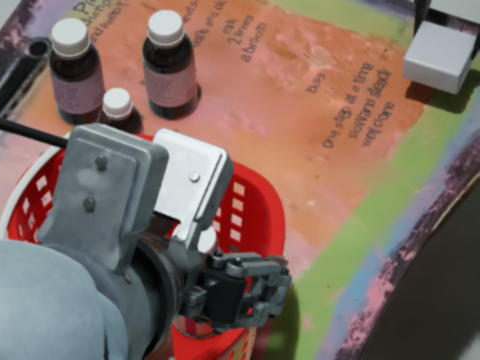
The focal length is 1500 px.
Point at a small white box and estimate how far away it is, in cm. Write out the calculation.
Pixel: (434, 62)
Edges: (411, 43), (471, 63)
Size in pixels = sqrt((471 - 411)^2 + (63 - 43)^2) = 63 px
True size: about 5.3 cm
Depth = focal length * true size / size in pixels = 1500 * 5.3 / 63 = 126.2 cm
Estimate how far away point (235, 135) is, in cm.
123.8
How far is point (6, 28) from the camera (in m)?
1.324
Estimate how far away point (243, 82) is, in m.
1.270
